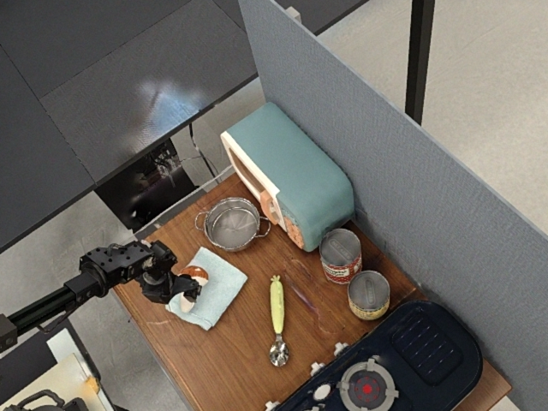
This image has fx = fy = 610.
Prompt: What is the direct line distance between the spoon at (x=282, y=353) and the surface at (x=502, y=98)?
[a] 1976 mm [b] 2957 mm [c] 1320 mm [d] 882 mm
Response: c

Prompt: Tell me whether the surface at (x=38, y=145) is closer to the camera than the spoon at (x=282, y=353).
[a] No [b] Yes
Response: a

Prompt: Depth to the silver metal pot at (x=231, y=228), please.
[a] 3643 mm [b] 1103 mm [c] 2446 mm [d] 1643 mm
Response: b

Prompt: Compute the depth of the surface at (x=233, y=295) in camera coordinates.
[a] 1035 mm [b] 1815 mm
Response: a

Prompt: How far is the surface at (x=155, y=50) from where the picture was taken?
[a] 5685 mm [b] 595 mm [c] 2679 mm [d] 1262 mm
Response: d

Prompt: Estimate how far the surface at (x=233, y=295) lies from the silver metal pot at (x=231, y=228) in the physical scene.
[a] 81 mm [b] 132 mm [c] 214 mm [d] 50 mm
Response: b

Prompt: Estimate how far from the lens the surface at (x=502, y=98) is.
[a] 3113 mm [b] 5019 mm [c] 1197 mm [d] 1930 mm
Response: d

Prompt: I'd like the distance from the camera to the surface at (x=86, y=168).
[a] 1755 mm [b] 1153 mm
Response: b

